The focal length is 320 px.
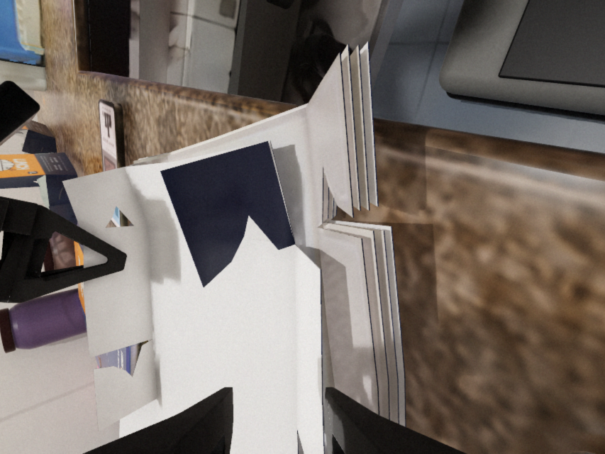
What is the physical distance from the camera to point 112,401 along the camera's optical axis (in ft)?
0.86

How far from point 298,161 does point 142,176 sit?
0.495 feet

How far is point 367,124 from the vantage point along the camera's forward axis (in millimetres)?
109

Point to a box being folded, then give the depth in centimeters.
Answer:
(213, 298), 22.5 centimeters

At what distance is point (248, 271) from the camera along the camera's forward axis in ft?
0.65

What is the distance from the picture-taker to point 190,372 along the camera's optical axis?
256mm

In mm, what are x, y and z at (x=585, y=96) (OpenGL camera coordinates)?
(493, 228, -590)

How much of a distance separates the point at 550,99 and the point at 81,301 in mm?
1030

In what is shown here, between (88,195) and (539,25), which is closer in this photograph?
(88,195)

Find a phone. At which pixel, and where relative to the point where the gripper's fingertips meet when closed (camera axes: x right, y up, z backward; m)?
[113,127], offset (-0.223, 0.181, -0.271)

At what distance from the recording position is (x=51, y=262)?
26.02 inches

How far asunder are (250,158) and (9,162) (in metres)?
0.74

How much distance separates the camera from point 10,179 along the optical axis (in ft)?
1.74

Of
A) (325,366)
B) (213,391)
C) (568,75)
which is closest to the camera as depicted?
(325,366)

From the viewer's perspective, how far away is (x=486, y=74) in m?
0.68

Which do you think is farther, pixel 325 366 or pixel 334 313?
pixel 325 366

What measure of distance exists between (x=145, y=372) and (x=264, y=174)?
24.5 centimetres

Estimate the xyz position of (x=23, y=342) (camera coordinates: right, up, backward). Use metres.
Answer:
(-0.576, -0.239, -0.623)

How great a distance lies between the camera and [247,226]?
193 millimetres
